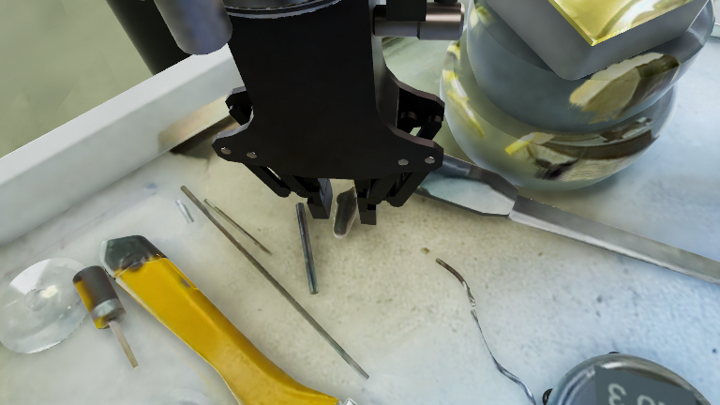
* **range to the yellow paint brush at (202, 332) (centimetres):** 21.7
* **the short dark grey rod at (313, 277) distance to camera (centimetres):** 23.2
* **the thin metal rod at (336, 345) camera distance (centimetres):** 21.8
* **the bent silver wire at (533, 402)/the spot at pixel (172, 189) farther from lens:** spot at pixel (172, 189)
